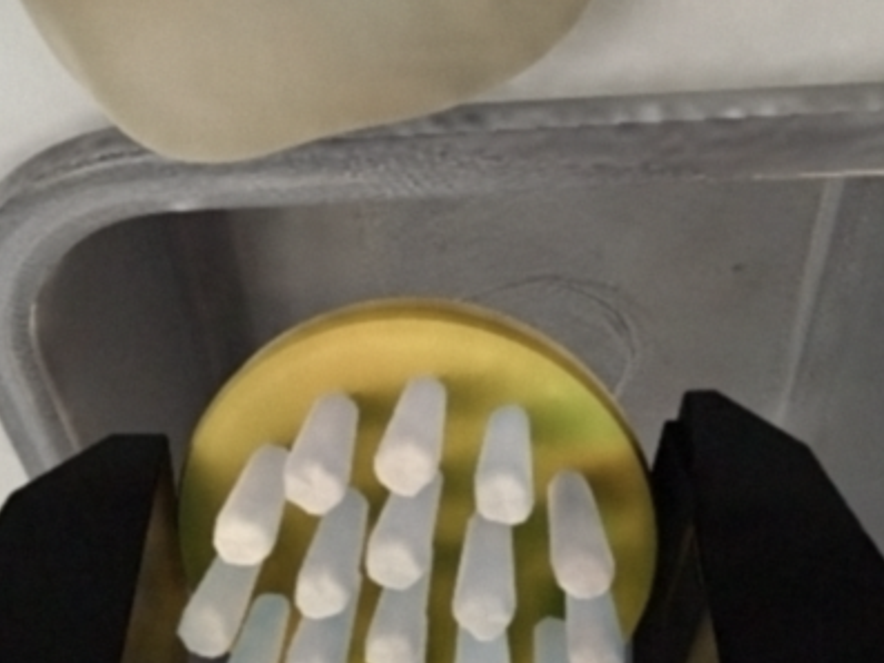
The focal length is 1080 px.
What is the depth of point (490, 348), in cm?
8.3
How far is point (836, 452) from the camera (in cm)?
26.5
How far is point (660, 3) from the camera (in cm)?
13.0
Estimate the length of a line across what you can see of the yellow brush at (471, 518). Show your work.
True size ≈ 4.0 cm
Edges: (175, 518), (659, 518)
Apparent size = 659 - 175 = 484 px
